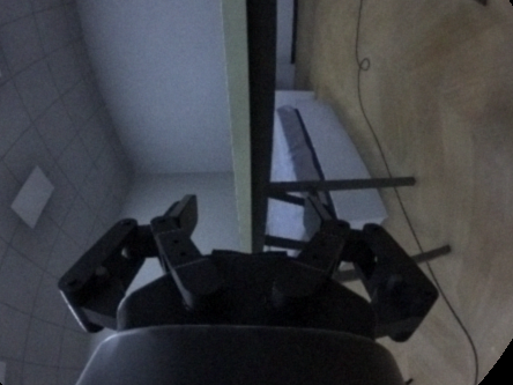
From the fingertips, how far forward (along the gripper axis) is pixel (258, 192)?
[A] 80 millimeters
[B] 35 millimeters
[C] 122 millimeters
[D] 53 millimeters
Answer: A
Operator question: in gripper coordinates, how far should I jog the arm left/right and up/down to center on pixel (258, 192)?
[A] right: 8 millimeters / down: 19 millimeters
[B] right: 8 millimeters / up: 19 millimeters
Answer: A
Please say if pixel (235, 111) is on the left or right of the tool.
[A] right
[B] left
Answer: B
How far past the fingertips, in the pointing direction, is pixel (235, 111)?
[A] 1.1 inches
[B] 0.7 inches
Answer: B
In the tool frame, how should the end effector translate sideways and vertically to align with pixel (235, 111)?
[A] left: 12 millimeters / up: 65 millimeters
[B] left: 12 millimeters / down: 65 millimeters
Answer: A
